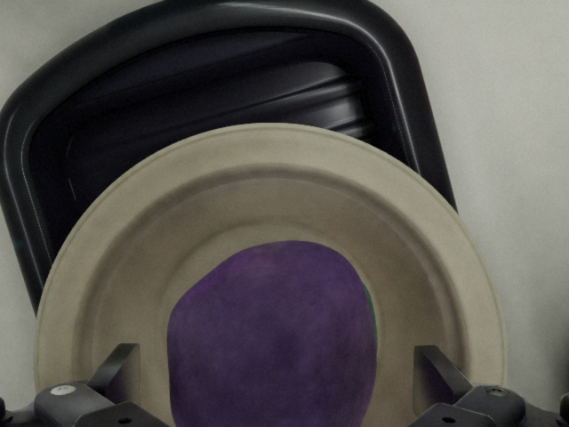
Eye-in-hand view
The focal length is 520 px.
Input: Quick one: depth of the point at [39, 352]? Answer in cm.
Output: Approximately 16.8 cm
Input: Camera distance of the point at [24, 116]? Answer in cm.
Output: Approximately 17.2 cm
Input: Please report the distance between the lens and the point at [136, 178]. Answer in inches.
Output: Approximately 6.5 in
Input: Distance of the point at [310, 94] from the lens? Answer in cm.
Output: Approximately 20.3 cm
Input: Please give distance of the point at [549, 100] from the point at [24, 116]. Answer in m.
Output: Approximately 0.197 m
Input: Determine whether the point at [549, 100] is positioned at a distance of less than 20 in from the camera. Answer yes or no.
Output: Yes
